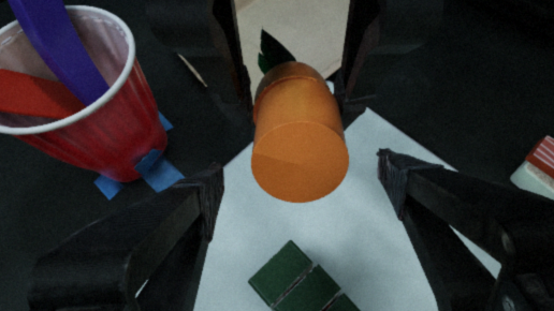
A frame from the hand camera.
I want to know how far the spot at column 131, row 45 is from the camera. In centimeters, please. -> 21.8 centimeters
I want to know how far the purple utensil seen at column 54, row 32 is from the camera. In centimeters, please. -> 22.7 centimeters
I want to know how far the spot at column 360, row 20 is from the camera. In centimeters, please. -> 15.2 centimeters
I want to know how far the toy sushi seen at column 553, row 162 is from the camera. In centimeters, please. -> 24.7 centimeters
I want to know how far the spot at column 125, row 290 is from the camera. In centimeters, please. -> 7.3 centimeters
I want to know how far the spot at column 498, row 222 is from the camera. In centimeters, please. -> 7.3 centimeters
